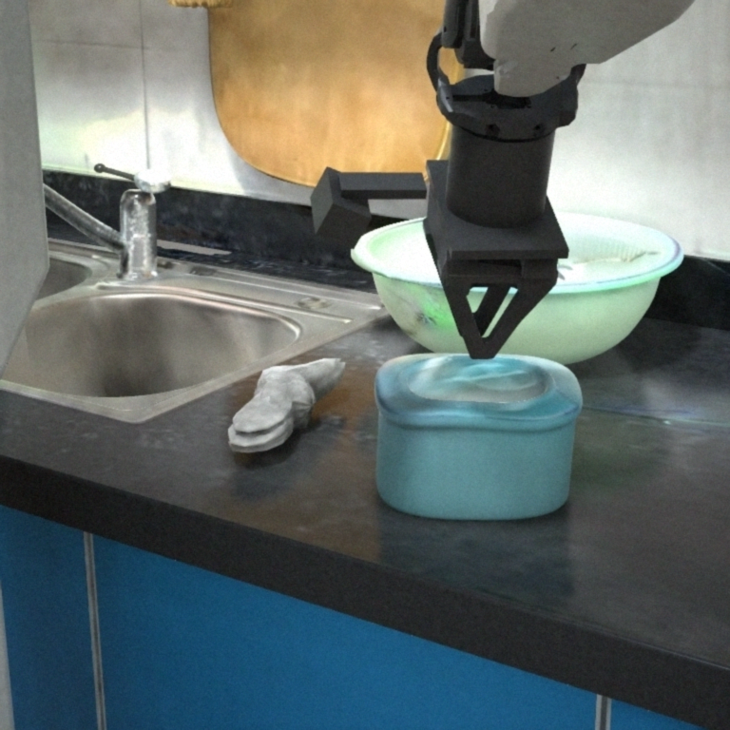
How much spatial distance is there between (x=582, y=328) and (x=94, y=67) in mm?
766

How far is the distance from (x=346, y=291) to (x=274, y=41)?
0.877 ft

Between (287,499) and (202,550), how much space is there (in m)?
0.06

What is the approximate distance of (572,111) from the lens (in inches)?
30.05

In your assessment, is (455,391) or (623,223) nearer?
(455,391)

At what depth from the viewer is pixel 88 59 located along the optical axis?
5.370 ft

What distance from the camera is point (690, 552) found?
0.85m

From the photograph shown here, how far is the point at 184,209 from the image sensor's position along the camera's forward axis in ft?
5.26

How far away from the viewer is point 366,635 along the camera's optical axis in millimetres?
886

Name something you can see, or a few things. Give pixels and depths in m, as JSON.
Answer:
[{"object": "blue plastic container", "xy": [460, 424], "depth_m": 0.865}, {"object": "faucet spout", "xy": [54, 200], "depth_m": 1.446}, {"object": "faucet handle", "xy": [145, 178], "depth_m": 1.456}, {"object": "grey cloth", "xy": [275, 393], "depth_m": 1.013}]

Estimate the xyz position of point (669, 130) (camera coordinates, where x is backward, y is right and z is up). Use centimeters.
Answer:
(-127.1, 27.3, 21.0)

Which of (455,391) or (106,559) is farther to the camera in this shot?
(106,559)

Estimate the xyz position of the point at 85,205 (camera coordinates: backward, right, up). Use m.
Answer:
(-1.691, -0.334, 0.190)

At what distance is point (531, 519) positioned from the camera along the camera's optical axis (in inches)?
35.27

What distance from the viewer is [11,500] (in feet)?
3.31

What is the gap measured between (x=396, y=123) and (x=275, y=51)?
0.526 feet

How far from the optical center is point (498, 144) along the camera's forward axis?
76.0 centimetres

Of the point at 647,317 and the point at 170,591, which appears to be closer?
the point at 170,591
